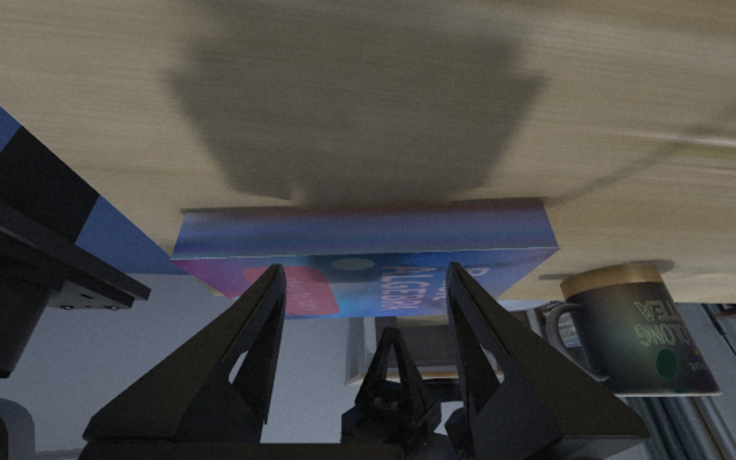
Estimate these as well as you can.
shallower of the spot at pixel (498,307) and the black mug at (621,324): The spot at pixel (498,307)
the spot at pixel (381,354) rearward offset from the spot at pixel (181,418): 24 cm
camera-nearest of the spot at pixel (189,359) and the spot at pixel (404,254): The spot at pixel (189,359)
